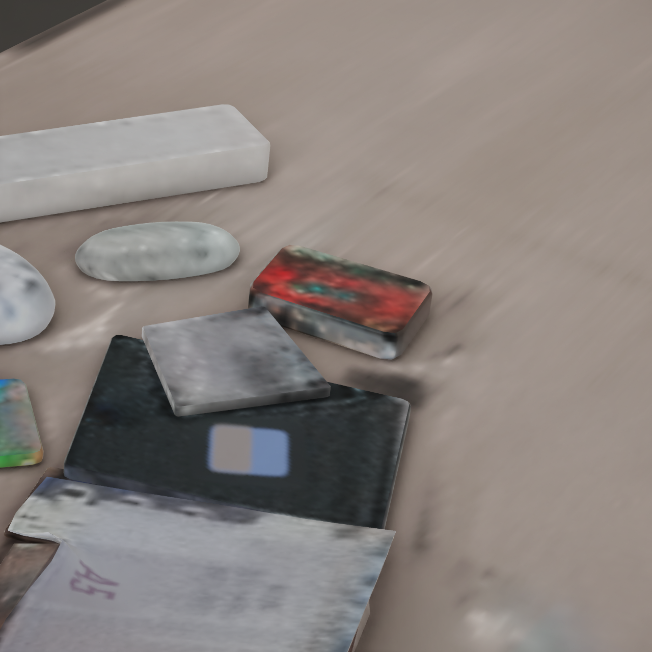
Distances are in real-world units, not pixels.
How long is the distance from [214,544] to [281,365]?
187 millimetres

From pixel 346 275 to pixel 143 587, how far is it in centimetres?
36.4

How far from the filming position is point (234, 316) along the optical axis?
4.286 ft

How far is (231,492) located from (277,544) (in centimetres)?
6.4

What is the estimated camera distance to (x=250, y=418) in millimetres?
1225

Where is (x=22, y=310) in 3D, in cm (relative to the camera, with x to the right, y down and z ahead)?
(-18.5, -0.9, 128.4)

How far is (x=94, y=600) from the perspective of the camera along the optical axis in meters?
1.045

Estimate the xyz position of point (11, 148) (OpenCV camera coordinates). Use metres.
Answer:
(-0.216, -0.122, 1.445)

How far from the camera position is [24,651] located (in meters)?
1.003

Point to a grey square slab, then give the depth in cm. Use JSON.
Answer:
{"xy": [182, 355], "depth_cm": 126.3}

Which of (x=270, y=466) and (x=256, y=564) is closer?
(x=256, y=564)

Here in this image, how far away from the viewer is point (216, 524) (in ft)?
3.695

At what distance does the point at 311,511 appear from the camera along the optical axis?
1.155 meters

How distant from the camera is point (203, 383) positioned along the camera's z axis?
1.239m

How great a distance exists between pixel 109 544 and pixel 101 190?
0.402m

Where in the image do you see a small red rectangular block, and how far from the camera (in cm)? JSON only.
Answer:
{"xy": [353, 300], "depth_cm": 133.9}

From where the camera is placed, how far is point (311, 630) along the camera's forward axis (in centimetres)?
101.3

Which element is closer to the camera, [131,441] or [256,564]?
[256,564]
